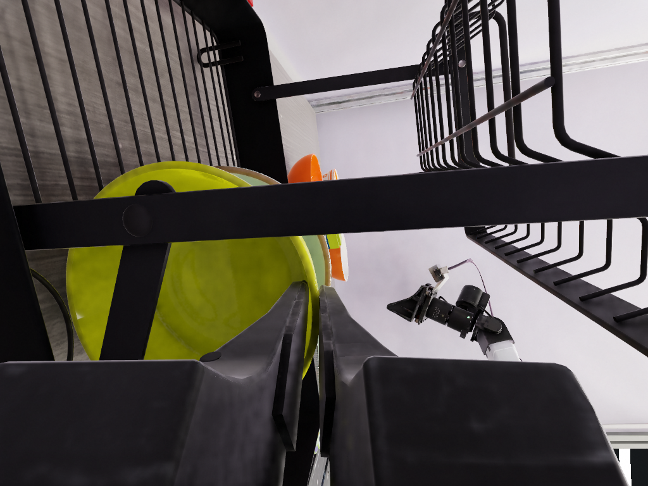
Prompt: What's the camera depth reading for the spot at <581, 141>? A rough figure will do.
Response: It's roughly 96 cm from the lens.

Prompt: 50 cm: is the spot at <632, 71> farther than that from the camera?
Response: yes

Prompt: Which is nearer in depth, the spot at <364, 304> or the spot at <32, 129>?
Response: The spot at <32, 129> is closer to the camera.

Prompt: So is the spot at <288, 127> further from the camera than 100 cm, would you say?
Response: no

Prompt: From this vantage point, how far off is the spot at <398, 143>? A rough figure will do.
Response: Around 103 cm.

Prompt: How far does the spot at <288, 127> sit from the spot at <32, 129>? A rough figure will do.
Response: Just about 54 cm.

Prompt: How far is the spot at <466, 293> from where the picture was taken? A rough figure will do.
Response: The depth is 92 cm.

